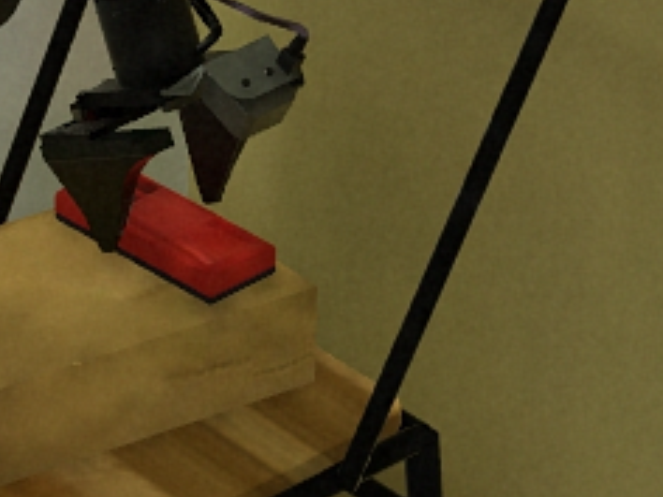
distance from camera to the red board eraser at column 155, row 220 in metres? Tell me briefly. It's 2.6 meters away.
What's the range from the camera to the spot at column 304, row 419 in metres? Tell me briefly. Maybe 2.6 meters.
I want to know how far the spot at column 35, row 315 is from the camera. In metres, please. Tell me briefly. I'd estimate 2.6 meters.
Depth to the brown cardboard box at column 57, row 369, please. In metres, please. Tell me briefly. About 2.5 meters from the camera.
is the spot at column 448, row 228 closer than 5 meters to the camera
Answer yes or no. Yes
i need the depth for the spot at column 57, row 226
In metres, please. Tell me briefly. 2.7 meters.
